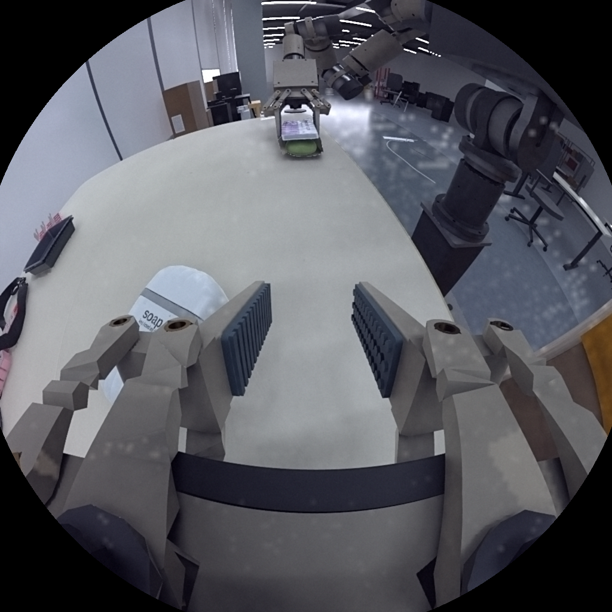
Depth to the baking tin located at <63, 225>, please. Answer in a sentence. Its depth is about 23.6 cm.
Is it the soap box located at <305, 132> or the spot at pixel <123, 269> that's farther from the camera? Tell me briefly. The soap box located at <305, 132>.
Distance of the spot at pixel <335, 248> relative to the baking tin located at <63, 225>? Tell me briefly. approx 51.4 cm
Compared with the spot at pixel <265, 382>, is the spot at pixel <244, 342> farther from the camera? no
In terms of depth, which comes first from the camera: the spot at pixel <369, 262> or the spot at pixel <502, 261>? Answer in a sentence. The spot at pixel <369, 262> is in front.
Which is nearer in depth, the spot at pixel <113, 177> or the spot at pixel <335, 248>? Answer in a sentence. That's the spot at pixel <335, 248>.
